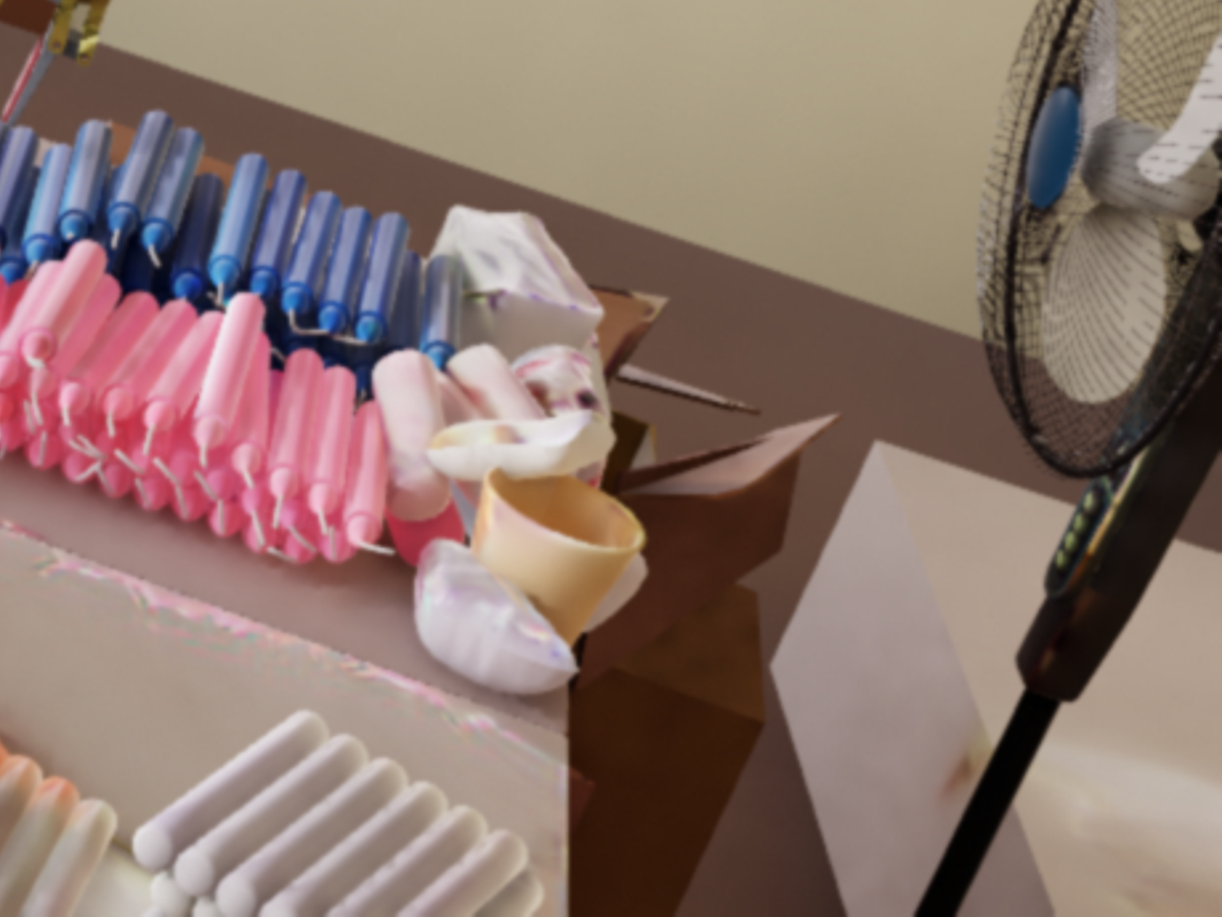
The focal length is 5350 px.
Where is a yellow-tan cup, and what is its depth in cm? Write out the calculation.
Pixel: (522, 543)
Edge pixels: (480, 492), (611, 587)
Size in pixels = √((611 − 480)² + (587 − 492)²) = 162 px
Actual size ≈ 9.6 cm
Depth = focal length × actual size ÷ size in pixels = 5350 × 9.6 ÷ 162 = 317.0 cm
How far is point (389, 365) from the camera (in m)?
3.304
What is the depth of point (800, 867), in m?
4.863
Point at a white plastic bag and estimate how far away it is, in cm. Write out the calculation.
Pixel: (524, 641)
Edge pixels: (417, 563), (544, 691)
Size in pixels = √((544 − 417)² + (691 − 563)²) = 180 px
Actual size ≈ 11.2 cm
Depth = focal length × actual size ÷ size in pixels = 5350 × 11.2 ÷ 180 = 332.9 cm
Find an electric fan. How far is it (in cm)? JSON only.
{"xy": [1119, 293], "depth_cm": 387.1}
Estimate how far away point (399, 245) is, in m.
3.503
